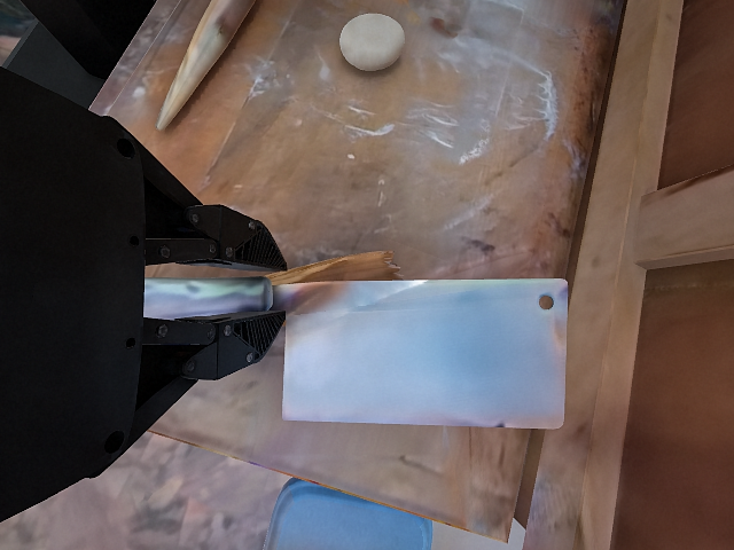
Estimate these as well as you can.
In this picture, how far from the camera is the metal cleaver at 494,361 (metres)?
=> 0.18
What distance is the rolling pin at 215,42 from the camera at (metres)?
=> 0.31
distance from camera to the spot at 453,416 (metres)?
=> 0.18
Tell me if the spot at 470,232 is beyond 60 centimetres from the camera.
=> no
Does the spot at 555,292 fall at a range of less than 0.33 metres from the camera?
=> yes
